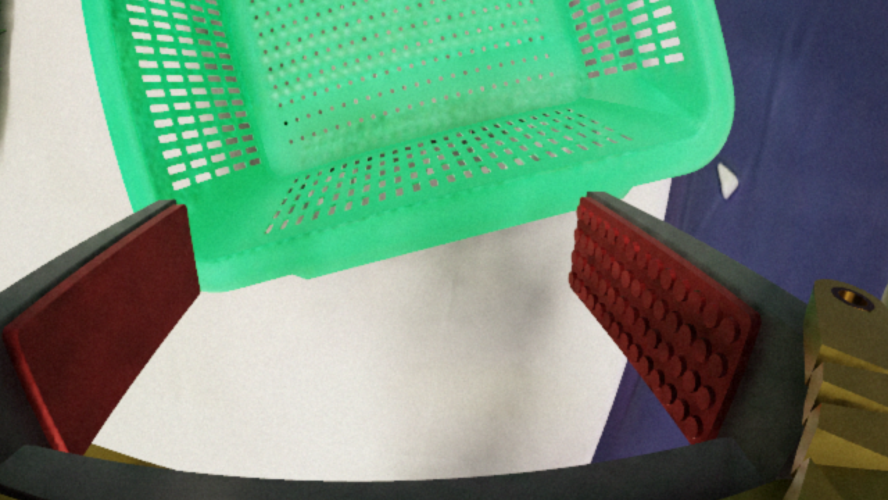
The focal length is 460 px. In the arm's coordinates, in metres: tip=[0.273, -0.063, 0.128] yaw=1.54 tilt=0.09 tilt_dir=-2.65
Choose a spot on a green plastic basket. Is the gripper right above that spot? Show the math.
Green plastic basket: pixel (699, 86)
Going straight down, the gripper lands at: (394, 174)
Gap right in the image ~ 0.133 m
Gap up in the image ~ 0.049 m
Image right, in the arm's axes = (cos(yaw), sin(yaw)) = (cos(1.54), sin(1.54)) = (0.031, 1.000)
Image up, in the arm's axes = (-sin(yaw), cos(yaw)) = (-1.000, 0.031)
Move = gap right * image right + gap up * image up = 0.133 * (0.031, 1.000) + 0.049 * (-1.000, 0.031) = (-0.045, 0.135) m
New position = tip + move = (0.273, -0.063) + (-0.045, 0.135) = (0.228, 0.072) m
Length of the move = sqrt((-0.045)**2 + 0.135**2) = 0.142 m
Lined up (within 0.02 m)? 0.142 >= 0.02, so no
